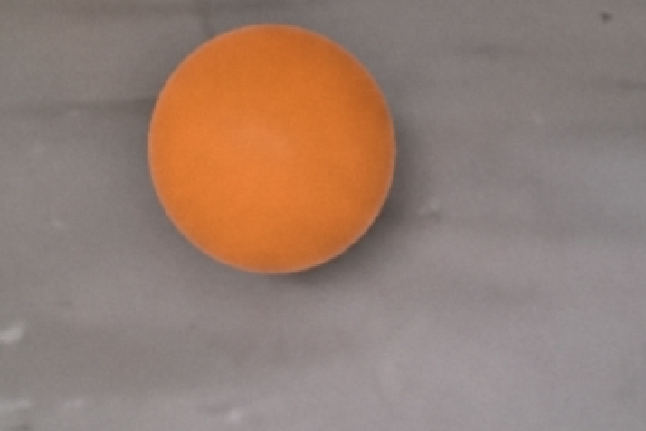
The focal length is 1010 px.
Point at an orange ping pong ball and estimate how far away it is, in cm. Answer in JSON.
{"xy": [275, 145], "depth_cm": 14.5}
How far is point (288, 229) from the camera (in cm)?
15.1
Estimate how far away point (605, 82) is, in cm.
20.8
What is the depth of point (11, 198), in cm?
17.3
